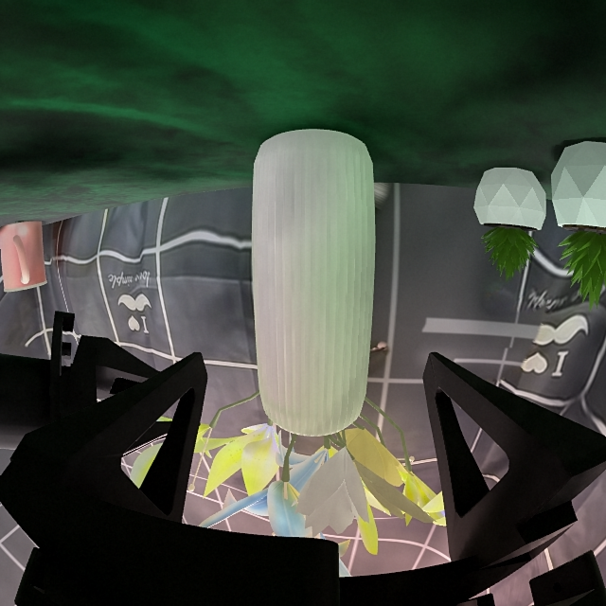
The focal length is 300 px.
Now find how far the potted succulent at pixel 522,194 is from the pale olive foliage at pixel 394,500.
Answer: 9 inches
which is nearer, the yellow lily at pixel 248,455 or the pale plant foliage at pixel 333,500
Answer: the pale plant foliage
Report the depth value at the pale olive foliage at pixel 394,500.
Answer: 6 inches
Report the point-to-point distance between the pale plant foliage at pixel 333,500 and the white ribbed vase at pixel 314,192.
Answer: 7 inches
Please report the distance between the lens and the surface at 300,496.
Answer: 6 inches
